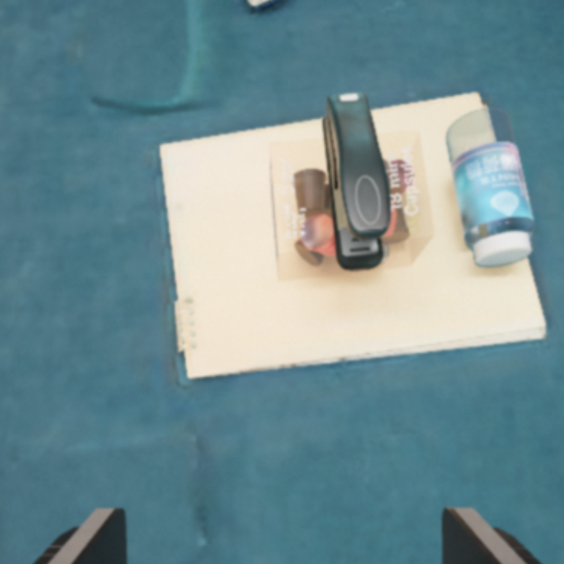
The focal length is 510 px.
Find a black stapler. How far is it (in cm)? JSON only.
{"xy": [362, 213], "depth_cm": 31.5}
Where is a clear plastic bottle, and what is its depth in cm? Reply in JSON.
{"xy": [493, 156], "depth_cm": 39.5}
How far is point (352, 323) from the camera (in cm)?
42.0
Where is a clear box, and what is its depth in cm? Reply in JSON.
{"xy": [299, 169], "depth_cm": 38.1}
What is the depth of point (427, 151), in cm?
45.3
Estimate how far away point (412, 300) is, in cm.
42.2
